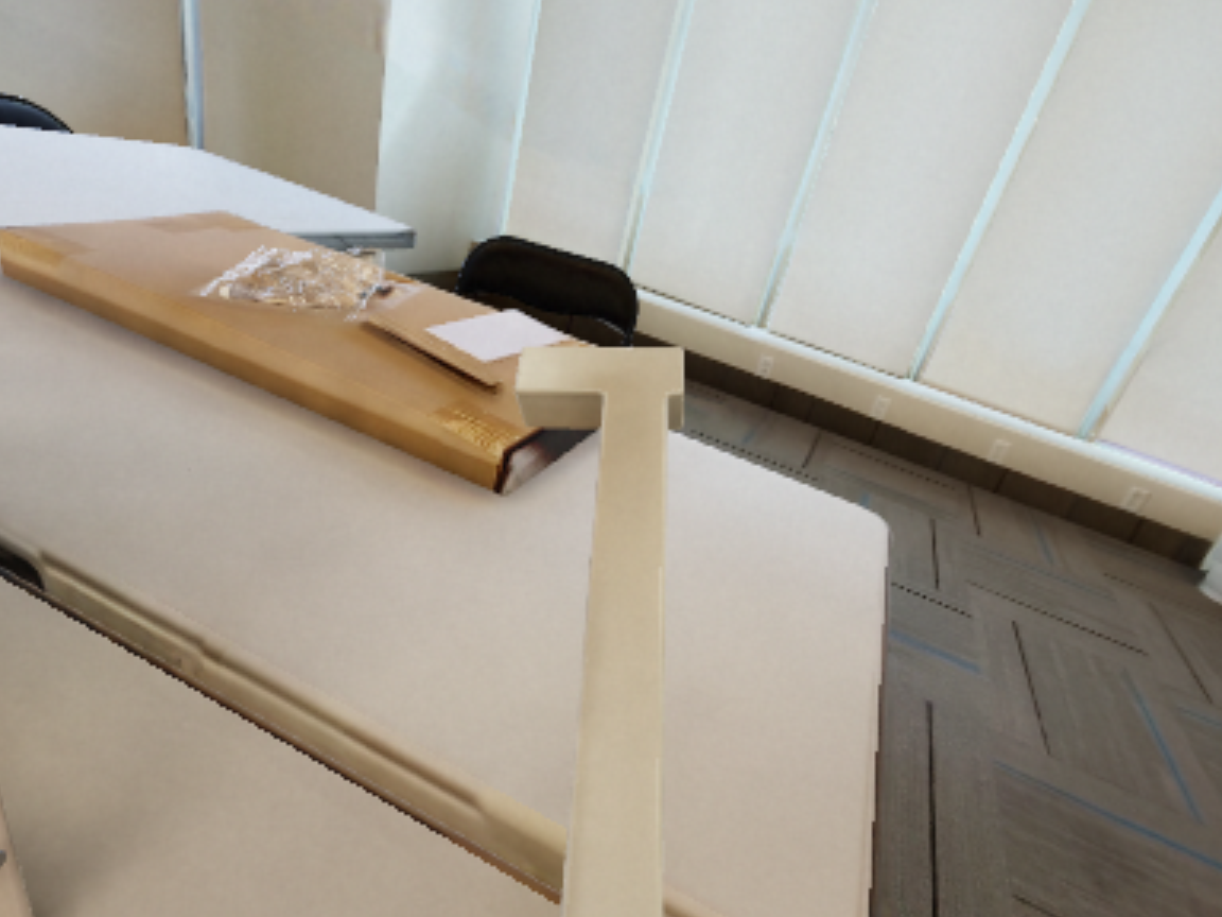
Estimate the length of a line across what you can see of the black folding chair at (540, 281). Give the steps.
Actual span ≈ 44.2 cm
Opposite edges: (464, 258), (639, 311)
Span in the image = sqrt((639 - 464)^2 + (311 - 258)^2) = 183 px
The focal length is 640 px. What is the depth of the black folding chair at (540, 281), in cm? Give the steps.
Depth = focal length * actual span / span in the image = 640 * 44.2 / 183 = 154.6 cm
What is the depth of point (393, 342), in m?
0.735
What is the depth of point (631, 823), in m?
0.106
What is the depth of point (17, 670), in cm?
33.7
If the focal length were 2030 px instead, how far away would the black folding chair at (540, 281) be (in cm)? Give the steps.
Depth = focal length * actual span / span in the image = 2030 * 44.2 / 183 = 490.3 cm
